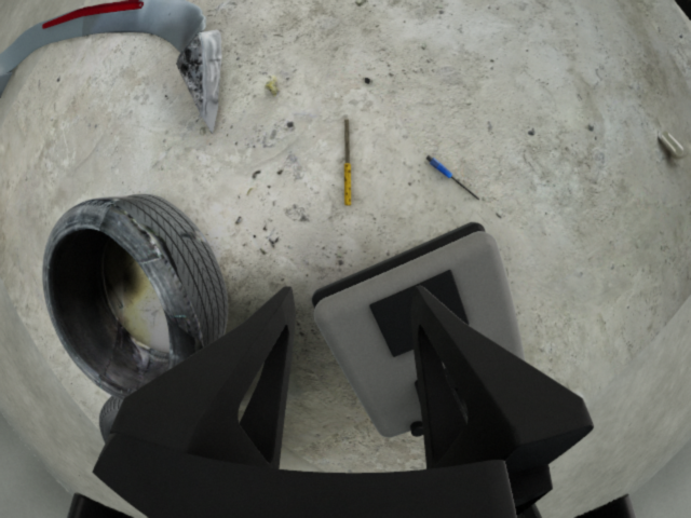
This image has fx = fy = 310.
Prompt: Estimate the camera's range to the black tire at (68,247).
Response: Along the camera's viewing axis, the black tire at (68,247) is 72.4 centimeters out.

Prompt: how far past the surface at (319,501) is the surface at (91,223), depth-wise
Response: The offset in depth of the surface at (91,223) relative to the surface at (319,501) is 54.0 centimeters.

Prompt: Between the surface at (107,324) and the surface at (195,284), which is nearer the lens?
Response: Between the surface at (195,284) and the surface at (107,324), the one that comes first in depth is the surface at (195,284).

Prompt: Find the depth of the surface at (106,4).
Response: Along the camera's viewing axis, the surface at (106,4) is 60.0 centimeters out.

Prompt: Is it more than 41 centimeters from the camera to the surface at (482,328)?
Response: Yes

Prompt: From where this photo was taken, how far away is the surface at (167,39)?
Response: The surface at (167,39) is at a depth of 69.2 centimeters.

